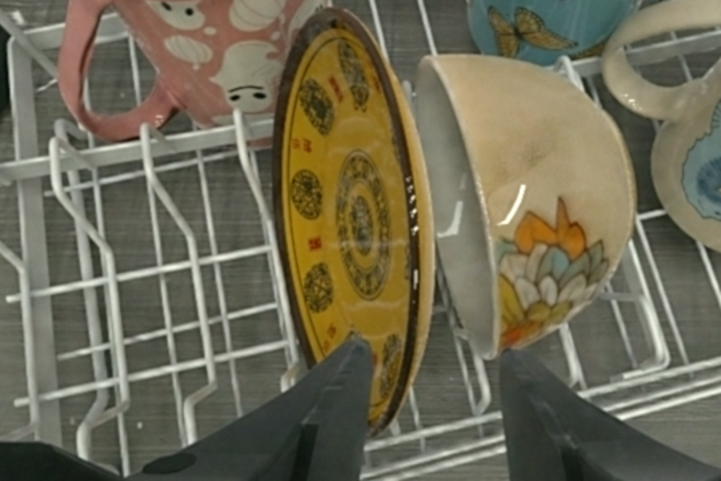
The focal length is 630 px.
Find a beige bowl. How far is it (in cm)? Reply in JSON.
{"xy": [536, 189], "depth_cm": 18.9}
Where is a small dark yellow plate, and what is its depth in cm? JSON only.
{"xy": [351, 201], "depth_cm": 24.4}
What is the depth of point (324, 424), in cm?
9.6
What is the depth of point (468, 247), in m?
0.294
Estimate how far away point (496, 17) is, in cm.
30.1
